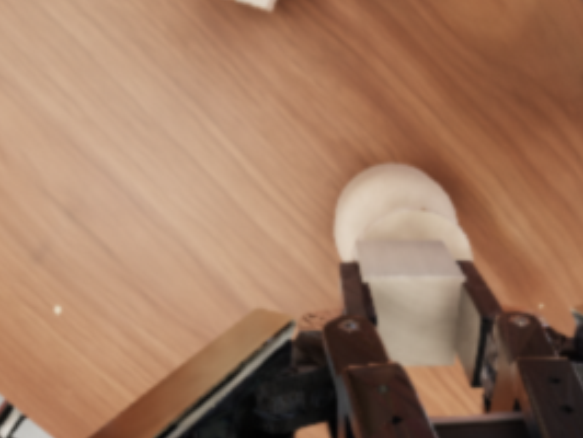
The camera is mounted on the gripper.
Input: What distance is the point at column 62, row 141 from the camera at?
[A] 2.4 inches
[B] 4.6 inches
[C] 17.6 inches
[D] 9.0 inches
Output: D
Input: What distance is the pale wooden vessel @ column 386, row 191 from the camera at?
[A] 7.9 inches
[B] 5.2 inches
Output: A
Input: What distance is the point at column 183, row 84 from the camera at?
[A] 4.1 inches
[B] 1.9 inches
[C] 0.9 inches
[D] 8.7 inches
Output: D
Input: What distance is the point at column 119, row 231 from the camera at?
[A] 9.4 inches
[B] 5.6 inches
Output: A
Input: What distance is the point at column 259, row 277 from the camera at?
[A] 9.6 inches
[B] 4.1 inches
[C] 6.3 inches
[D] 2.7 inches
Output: A
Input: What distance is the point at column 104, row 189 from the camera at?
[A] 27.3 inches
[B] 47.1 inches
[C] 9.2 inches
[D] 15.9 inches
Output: C
